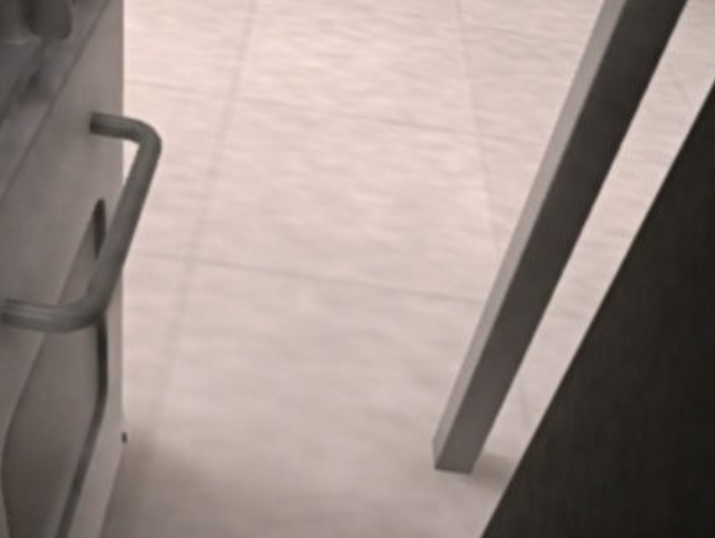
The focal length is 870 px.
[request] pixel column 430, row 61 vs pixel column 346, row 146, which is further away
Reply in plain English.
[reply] I'd go with pixel column 430, row 61.
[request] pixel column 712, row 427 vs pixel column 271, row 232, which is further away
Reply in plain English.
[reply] I'd go with pixel column 271, row 232.
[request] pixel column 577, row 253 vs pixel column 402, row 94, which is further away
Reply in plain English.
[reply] I'd go with pixel column 402, row 94.
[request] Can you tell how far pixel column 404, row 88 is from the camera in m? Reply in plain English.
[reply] Its depth is about 1.15 m.
